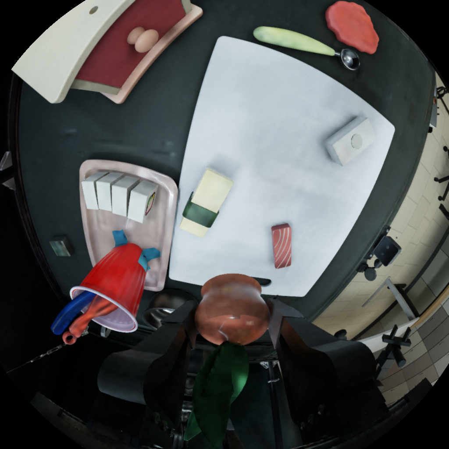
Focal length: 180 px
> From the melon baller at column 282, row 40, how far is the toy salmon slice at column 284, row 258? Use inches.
About 11.3 inches
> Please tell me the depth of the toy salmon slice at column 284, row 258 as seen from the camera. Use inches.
About 10.3 inches
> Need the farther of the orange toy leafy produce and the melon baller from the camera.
The melon baller
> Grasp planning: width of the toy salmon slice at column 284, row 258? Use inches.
About 1.1 inches
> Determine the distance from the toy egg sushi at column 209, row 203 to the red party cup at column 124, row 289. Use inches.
About 5.7 inches
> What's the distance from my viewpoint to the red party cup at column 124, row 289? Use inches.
About 7.3 inches
